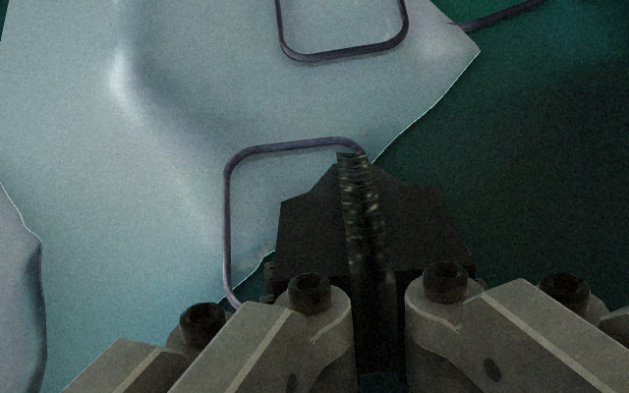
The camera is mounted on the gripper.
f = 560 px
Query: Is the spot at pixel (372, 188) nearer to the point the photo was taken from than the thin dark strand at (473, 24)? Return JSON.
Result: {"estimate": true}
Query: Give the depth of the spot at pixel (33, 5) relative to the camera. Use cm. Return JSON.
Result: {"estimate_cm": 17}
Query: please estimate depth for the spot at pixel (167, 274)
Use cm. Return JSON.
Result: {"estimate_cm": 13}
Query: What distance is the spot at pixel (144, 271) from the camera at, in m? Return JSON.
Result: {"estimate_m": 0.13}
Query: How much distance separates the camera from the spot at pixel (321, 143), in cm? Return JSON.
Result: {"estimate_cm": 14}
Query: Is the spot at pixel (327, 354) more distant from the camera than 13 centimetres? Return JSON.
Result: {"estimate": false}
